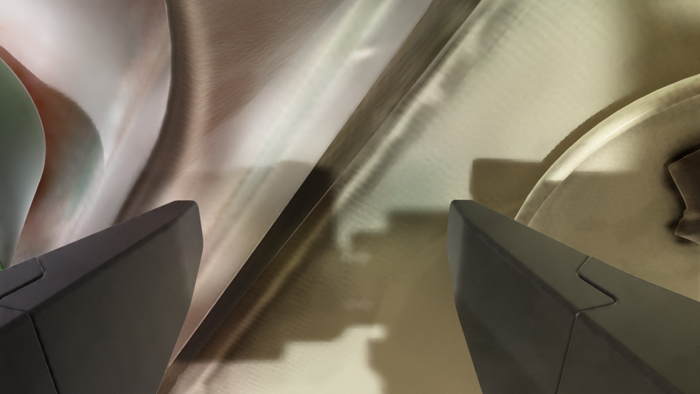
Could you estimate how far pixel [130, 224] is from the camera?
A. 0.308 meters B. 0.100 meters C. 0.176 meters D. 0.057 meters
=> B
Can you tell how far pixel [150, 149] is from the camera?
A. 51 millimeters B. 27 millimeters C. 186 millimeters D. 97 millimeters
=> C
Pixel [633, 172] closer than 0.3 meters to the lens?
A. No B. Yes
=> B
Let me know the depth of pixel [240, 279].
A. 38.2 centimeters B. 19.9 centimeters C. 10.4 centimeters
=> B
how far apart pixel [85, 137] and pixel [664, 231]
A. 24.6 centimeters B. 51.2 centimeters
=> A
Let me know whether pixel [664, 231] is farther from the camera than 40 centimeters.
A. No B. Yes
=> A
